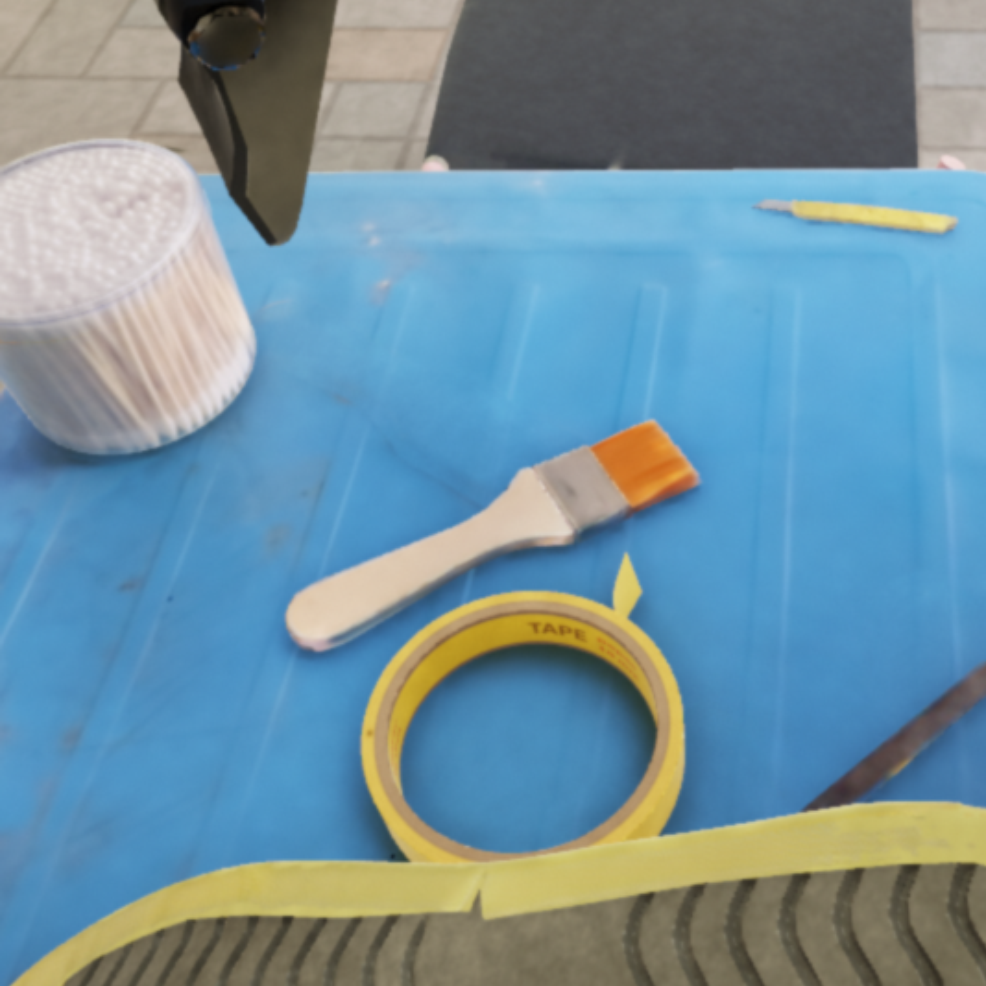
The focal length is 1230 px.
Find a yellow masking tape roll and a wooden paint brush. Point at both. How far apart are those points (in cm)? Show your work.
Yellow masking tape roll: pixel (486, 634), depth ≈ 36.6 cm
Wooden paint brush: pixel (565, 499), depth ≈ 39.9 cm
Difference across the image ≈ 4.8 cm
Depth difference = 39.9 - 36.6 = 3.3 cm
Straight-line distance = √(difference across the image² + depth difference²) = √(4.8² + 3.3²) = 5.8 cm
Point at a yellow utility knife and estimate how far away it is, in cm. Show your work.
Pixel: (861, 215)
Edges: (757, 203), (956, 225)
Apparent size = √((956 - 757)² + (225 - 203)²) = 200 px
Real size ≈ 7.7 cm
Distance from the camera = focal length × real size / apparent size = 1230 × 7.7 / 200 = 47.4 cm
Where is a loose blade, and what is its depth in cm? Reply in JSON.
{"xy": [911, 745], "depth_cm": 34.3}
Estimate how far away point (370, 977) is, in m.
0.230
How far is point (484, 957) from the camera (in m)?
0.218
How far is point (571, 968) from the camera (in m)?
0.209
